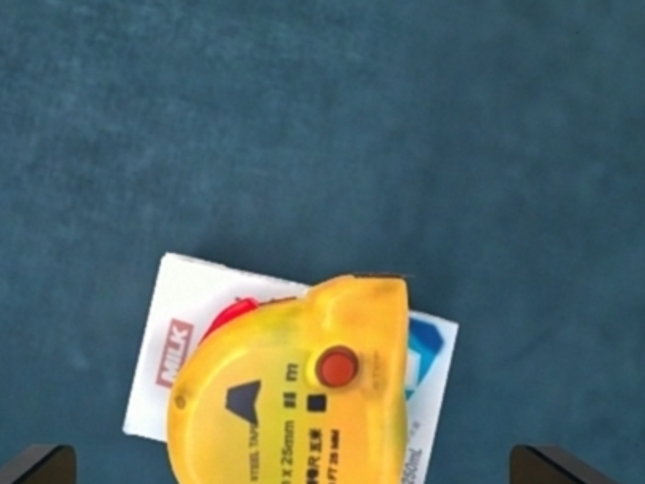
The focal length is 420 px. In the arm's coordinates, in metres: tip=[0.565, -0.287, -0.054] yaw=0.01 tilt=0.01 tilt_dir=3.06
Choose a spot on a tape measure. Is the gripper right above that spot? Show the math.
Tape measure: pixel (281, 429)
Where the gripper would land: (288, 437)
Error right in the image ≈ -0.002 m
Error up in the image ≈ 0.003 m
Image right, in the arm's axes = (cos(yaw), sin(yaw)) = (cos(0.01), sin(0.01)) = (1.000, 0.010)
Image up, in the arm's axes = (-sin(yaw), cos(yaw)) = (-0.010, 1.000)
Move = error right × image right + error up × image up = -0.002 × (1.000, 0.010) + 0.003 × (-0.010, 1.000) = (-0.002, 0.003) m
Target = tip + move = (0.565, -0.287) + (-0.002, 0.003) = (0.563, -0.284) m
Length of the move = √((-0.002)² + 0.003²) = 0.004 m
Lined up (within 0.02 m)? 0.004 < 0.02, so yes
